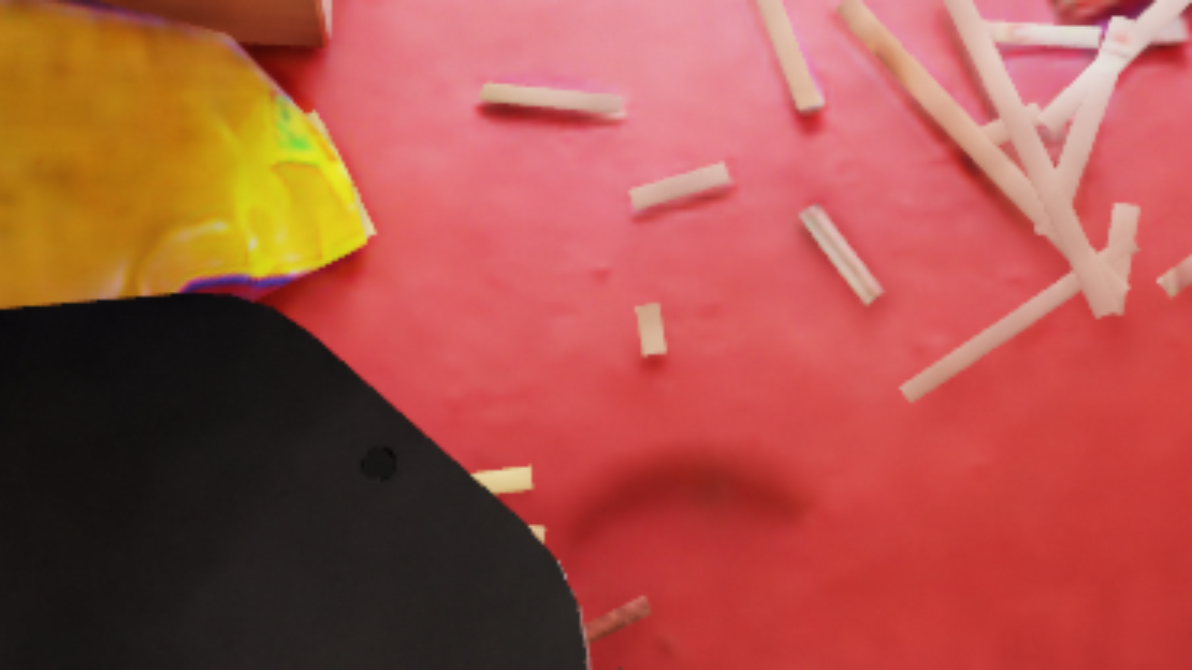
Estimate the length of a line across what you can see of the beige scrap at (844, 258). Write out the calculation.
Real span ≈ 5.2 cm
Opposite edges: (808, 209), (875, 299)
Apparent span = √((875 − 808)² + (299 − 209)²) = 112 px
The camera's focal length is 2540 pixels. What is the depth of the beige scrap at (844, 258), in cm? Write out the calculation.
Distance = focal length × real span / apparent span = 2540 × 5.2 / 112 = 117.9 cm
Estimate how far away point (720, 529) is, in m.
1.136
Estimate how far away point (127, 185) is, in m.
1.178
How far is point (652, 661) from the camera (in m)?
1.124
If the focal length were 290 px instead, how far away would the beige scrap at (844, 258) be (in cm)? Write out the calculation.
Distance = focal length × real span / apparent span = 290 × 5.2 / 112 = 13.5 cm
